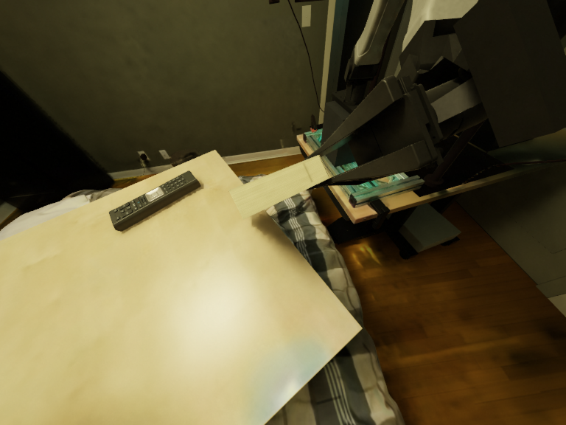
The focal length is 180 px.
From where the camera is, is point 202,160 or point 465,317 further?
point 465,317

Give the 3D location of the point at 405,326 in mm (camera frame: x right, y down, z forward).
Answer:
(759, 704, 1129)

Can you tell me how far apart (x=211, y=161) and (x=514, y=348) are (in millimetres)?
1833

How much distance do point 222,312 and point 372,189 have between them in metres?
0.60

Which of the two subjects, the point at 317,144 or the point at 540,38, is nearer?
the point at 540,38

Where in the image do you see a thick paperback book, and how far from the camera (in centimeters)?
(282,189), 19.2 centimeters

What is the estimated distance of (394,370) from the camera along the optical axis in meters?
1.01

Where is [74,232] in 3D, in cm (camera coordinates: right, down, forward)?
(-45.2, 4.2, 39.4)

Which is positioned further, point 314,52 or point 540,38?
point 314,52

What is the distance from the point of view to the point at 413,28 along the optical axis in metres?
0.23

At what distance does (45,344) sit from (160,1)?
2.01 meters

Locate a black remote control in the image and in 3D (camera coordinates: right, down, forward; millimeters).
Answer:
(127, 216), at (-319, 8, 375)

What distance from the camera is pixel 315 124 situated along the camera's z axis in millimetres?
913

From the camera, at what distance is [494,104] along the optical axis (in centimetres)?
12.3

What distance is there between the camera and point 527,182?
1193 millimetres

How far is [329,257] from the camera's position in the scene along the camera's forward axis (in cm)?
74.3

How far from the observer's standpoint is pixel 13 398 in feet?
0.78

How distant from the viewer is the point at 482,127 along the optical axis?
762 millimetres

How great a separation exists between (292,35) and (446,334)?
2396 mm
